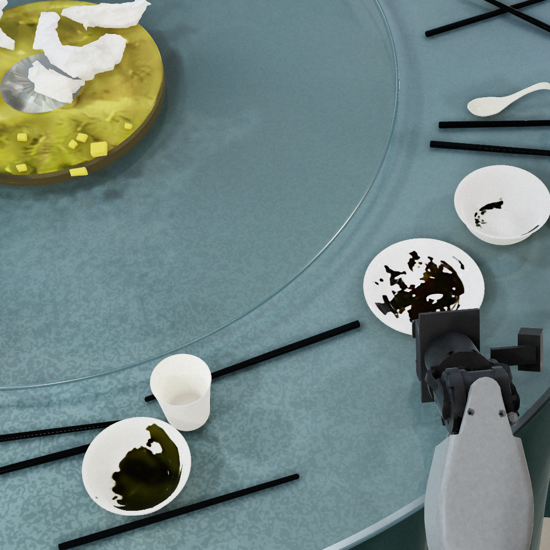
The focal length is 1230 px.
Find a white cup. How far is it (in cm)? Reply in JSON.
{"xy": [184, 393], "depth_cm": 141.0}
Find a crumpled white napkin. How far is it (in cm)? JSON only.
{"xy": [127, 10], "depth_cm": 174.2}
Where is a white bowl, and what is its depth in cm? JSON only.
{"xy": [146, 478], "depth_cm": 134.9}
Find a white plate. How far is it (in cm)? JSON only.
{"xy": [417, 286], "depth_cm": 148.3}
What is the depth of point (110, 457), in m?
1.354
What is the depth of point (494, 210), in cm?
154.1
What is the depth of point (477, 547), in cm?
113.7
